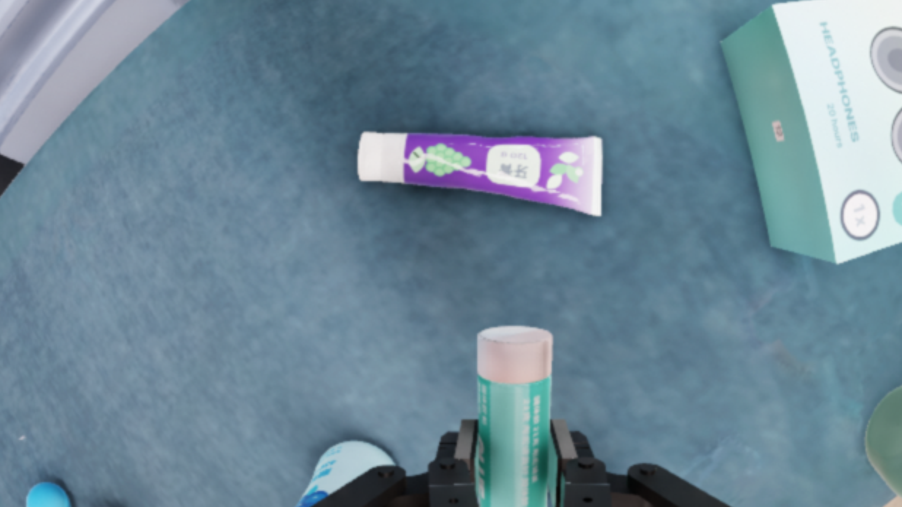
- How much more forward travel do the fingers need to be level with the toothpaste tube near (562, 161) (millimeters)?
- 190 millimeters
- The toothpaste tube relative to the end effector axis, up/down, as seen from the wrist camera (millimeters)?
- 116 millimeters up
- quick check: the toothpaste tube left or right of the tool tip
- right
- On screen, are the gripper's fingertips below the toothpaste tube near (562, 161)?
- yes
